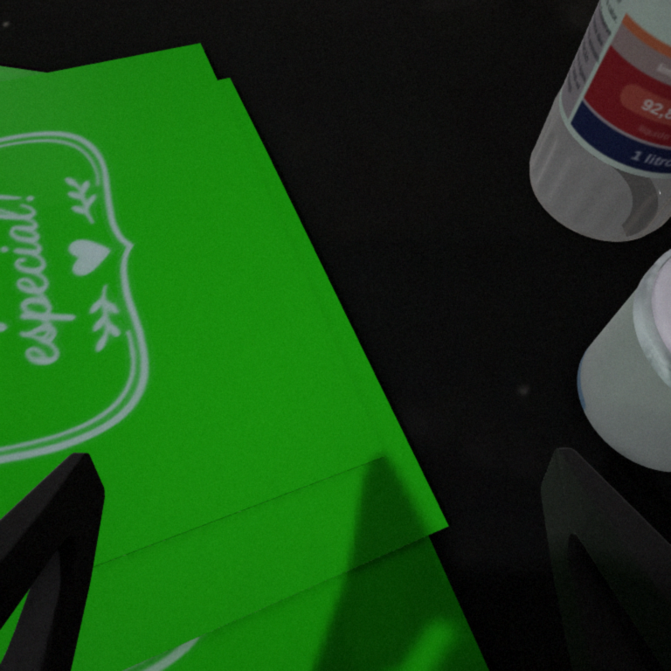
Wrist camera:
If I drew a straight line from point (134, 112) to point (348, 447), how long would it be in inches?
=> Around 9.2 inches
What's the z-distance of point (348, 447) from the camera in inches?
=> Around 10.5 inches
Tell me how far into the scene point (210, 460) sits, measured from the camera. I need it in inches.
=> Around 10.2 inches
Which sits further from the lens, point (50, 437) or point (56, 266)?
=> Point (56, 266)
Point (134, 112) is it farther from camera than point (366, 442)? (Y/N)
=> Y
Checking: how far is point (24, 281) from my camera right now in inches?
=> Around 11.6 inches
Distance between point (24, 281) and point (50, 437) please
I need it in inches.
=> Around 3.2 inches
